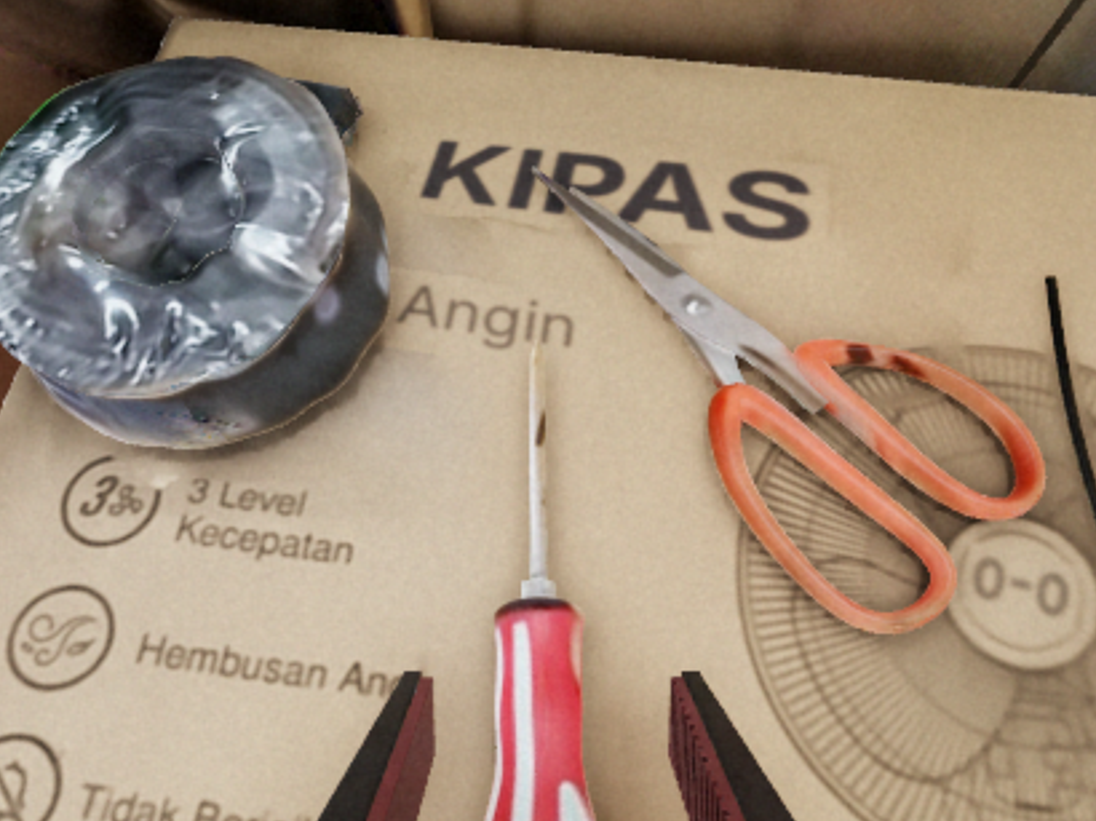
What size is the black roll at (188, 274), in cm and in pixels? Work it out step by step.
Physical size ≈ 14.6 cm
Edge pixels: (77, 83), (277, 427)
Size in pixels = √((277 − 77)² + (427 − 83)²) = 398 px
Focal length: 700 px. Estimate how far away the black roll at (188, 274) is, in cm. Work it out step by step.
Depth = focal length × physical size ÷ size in pixels = 700 × 14.6 ÷ 398 = 25.7 cm
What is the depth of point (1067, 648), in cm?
24.2
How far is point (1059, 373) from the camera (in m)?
0.277
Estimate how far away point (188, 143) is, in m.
0.250
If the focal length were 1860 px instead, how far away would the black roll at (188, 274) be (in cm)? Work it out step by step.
Depth = focal length × physical size ÷ size in pixels = 1860 × 14.6 ÷ 398 = 68.2 cm
